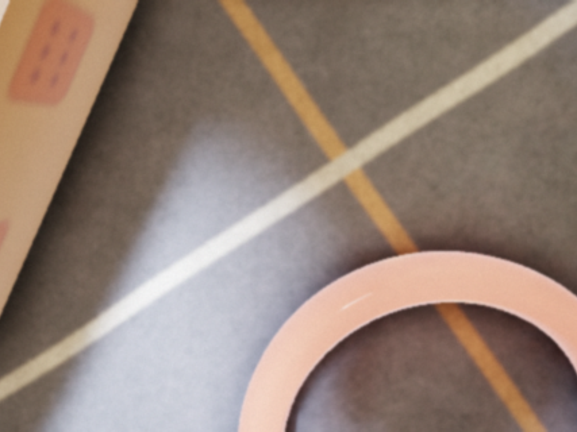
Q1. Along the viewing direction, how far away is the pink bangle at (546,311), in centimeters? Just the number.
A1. 10.5

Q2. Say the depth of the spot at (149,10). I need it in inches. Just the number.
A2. 4.3

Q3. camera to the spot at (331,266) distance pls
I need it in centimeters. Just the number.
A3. 11.8

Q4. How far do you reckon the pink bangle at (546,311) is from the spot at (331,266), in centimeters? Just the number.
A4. 3.8

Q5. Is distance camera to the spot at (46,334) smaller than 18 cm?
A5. yes

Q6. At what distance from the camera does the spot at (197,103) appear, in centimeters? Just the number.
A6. 11.3

